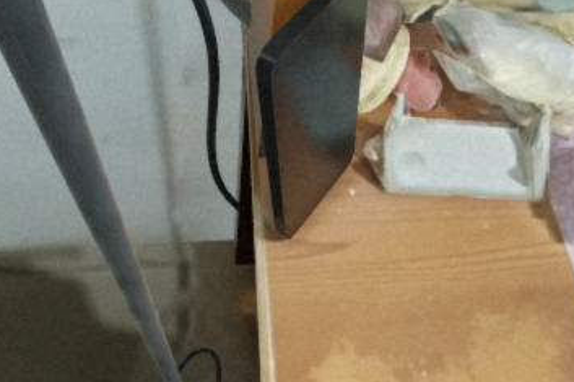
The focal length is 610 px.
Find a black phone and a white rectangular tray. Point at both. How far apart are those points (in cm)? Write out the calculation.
Black phone: pixel (296, 103), depth ≈ 28.5 cm
White rectangular tray: pixel (428, 164), depth ≈ 39.8 cm
Difference across the image ≈ 9.9 cm
Depth difference = 39.8 - 28.5 = 11.3 cm
Total distance = sqrt(difference across the image^2 + depth difference^2) = sqrt(9.9^2 + 11.3^2) = 15.0 cm
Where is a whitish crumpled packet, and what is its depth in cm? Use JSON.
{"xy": [524, 64], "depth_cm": 38.9}
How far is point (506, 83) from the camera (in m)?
0.389
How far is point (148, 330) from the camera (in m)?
0.239
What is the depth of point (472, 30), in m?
0.404
